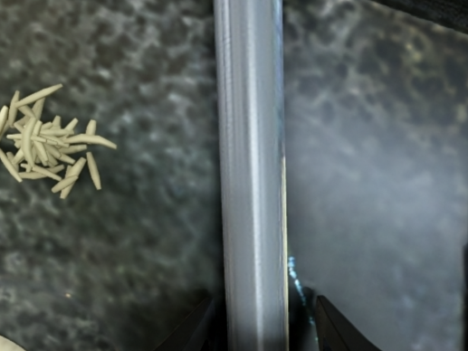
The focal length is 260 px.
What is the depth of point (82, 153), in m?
0.106
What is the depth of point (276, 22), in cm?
8.3
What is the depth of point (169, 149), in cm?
10.6
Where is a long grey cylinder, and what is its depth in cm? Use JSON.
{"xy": [249, 37], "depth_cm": 7.9}
